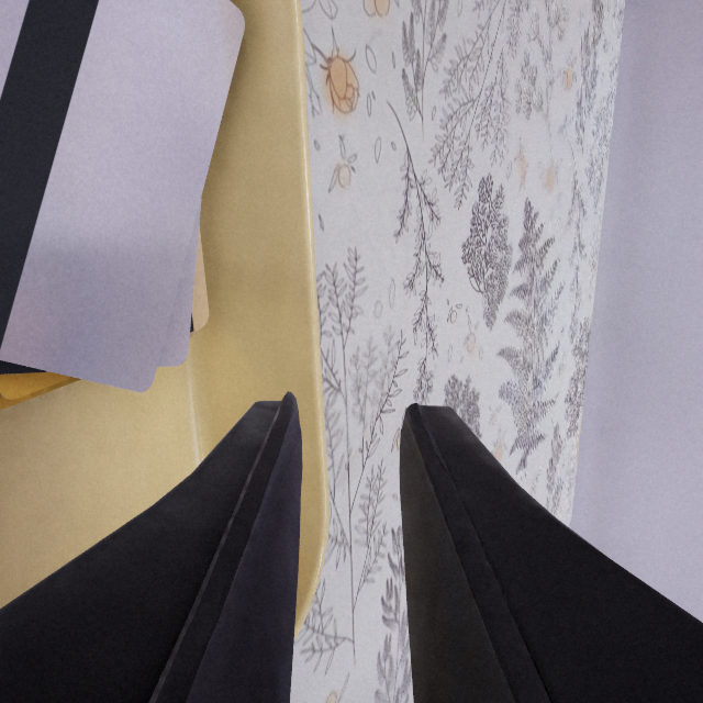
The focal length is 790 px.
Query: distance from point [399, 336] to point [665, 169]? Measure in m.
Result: The distance is about 0.318 m.
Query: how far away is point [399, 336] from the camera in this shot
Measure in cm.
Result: It's 32.2 cm away.
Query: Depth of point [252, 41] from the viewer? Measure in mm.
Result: It's about 180 mm away.
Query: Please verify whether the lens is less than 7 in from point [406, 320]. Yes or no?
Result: no
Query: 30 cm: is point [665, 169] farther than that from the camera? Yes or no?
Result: yes
